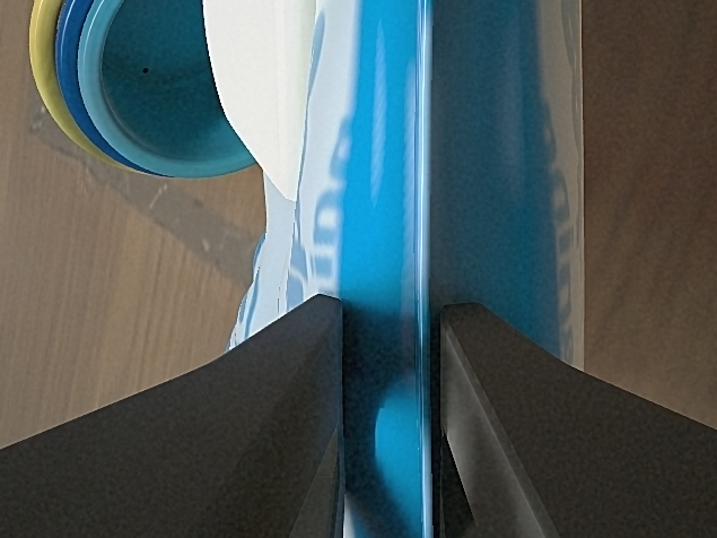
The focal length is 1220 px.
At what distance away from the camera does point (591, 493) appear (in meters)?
0.056

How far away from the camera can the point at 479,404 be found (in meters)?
0.075

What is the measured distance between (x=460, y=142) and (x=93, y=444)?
0.052 m

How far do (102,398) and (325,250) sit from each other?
384 mm

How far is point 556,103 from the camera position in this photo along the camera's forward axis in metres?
0.115

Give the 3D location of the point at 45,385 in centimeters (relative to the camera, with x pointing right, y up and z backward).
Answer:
(-13.0, -4.8, -51.5)

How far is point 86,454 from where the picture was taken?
6.3cm

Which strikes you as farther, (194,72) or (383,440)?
(194,72)

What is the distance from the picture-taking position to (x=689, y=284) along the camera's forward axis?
0.907 ft

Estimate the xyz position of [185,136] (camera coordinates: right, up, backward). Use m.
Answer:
(-0.050, 0.038, -0.353)

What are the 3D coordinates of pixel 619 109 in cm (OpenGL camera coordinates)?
(6.2, 3.8, -28.5)

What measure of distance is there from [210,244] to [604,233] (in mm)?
165

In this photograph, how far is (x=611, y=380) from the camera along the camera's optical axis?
296 millimetres

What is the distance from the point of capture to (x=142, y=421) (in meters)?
0.069

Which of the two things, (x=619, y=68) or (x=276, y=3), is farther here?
(x=619, y=68)

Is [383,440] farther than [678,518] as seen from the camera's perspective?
Yes

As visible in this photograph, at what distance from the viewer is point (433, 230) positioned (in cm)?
10.7

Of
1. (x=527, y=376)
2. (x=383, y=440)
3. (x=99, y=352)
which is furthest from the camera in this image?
(x=99, y=352)

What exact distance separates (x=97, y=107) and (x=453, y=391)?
244 millimetres

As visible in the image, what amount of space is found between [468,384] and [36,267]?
17.78 inches

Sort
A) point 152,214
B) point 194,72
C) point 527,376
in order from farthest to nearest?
point 152,214 > point 194,72 > point 527,376

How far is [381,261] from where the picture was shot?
10.8cm

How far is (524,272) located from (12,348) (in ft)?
1.491
